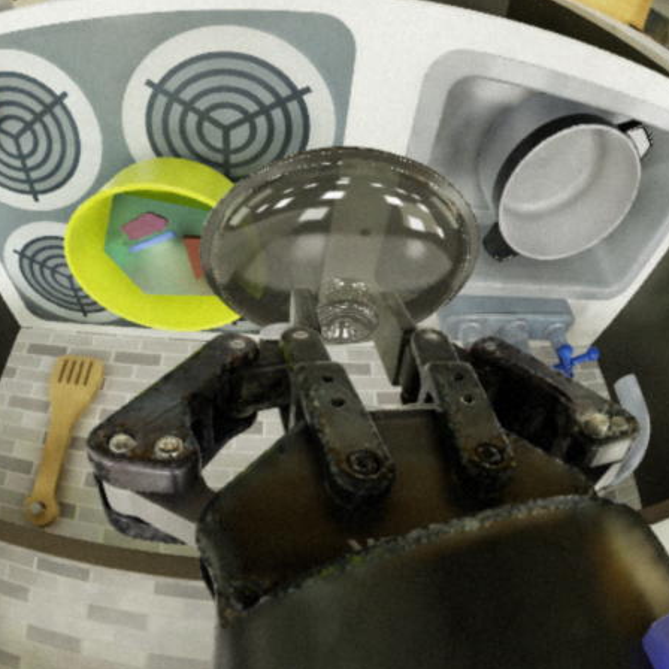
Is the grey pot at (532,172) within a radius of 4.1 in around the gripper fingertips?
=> no
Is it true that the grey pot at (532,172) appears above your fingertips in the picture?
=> yes
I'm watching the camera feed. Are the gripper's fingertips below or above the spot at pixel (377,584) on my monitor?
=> above
